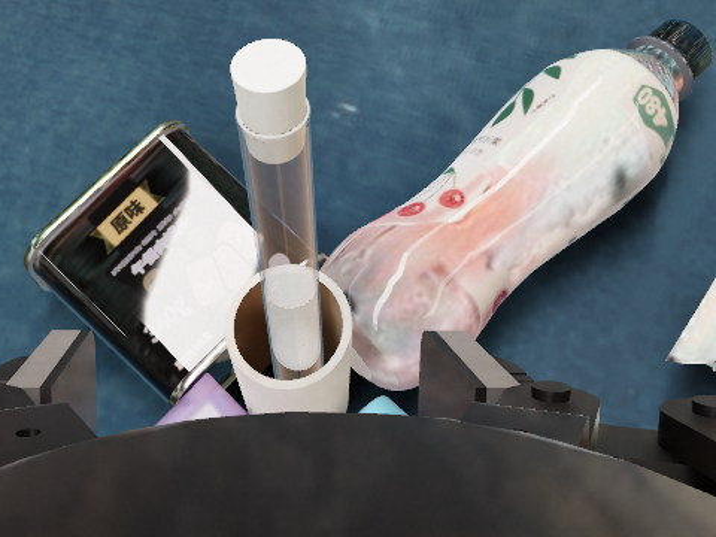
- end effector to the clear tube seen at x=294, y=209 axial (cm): 12.2
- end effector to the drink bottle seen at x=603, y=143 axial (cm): 23.3
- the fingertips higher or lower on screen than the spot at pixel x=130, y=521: higher
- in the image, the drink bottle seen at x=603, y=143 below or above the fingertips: above
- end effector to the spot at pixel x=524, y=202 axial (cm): 22.6
